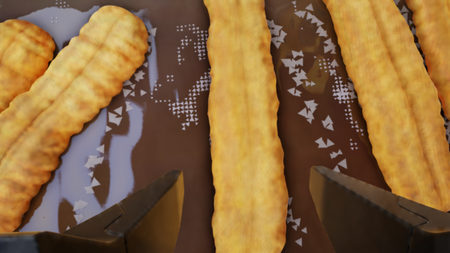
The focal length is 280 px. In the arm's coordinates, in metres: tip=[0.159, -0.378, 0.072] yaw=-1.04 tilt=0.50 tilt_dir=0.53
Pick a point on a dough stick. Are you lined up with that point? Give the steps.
Dough stick: pixel (46, 125)
Where the gripper would land: (238, 181)
Offset right in the picture ≈ -0.121 m
Offset up in the picture ≈ 0.039 m
Picture right, in the arm's axes = (cos(yaw), sin(yaw)) = (cos(-1.04), sin(-1.04)) = (0.506, -0.862)
Picture up, in the arm's axes = (-sin(yaw), cos(yaw)) = (0.862, 0.506)
Move = offset right * picture right + offset up * picture up = -0.121 * (0.506, -0.862) + 0.039 * (0.862, 0.506) = (-0.028, 0.124) m
Goal = tip + move = (0.159, -0.378) + (-0.028, 0.124) = (0.131, -0.254) m
Distance to move = sqrt((-0.028)^2 + 0.124^2) = 0.127 m
Lined up (within 0.02 m)? 0.127 >= 0.02, so no
